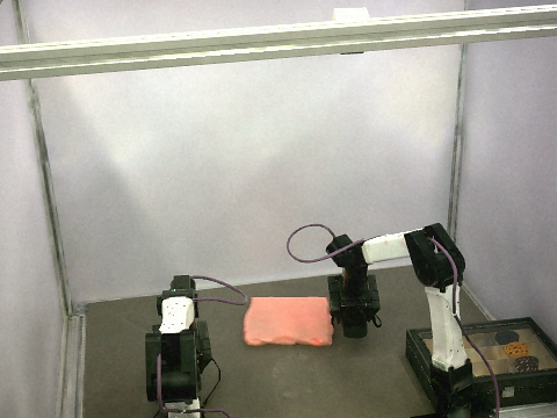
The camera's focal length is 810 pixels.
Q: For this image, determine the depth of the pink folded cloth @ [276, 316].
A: 2.29 m
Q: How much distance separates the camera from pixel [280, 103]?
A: 2.32 m
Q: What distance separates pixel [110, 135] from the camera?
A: 2.25 m
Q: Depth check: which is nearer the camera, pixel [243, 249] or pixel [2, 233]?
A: pixel [2, 233]
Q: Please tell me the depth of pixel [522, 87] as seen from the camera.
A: 2.04 m
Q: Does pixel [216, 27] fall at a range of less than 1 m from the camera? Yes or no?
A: no
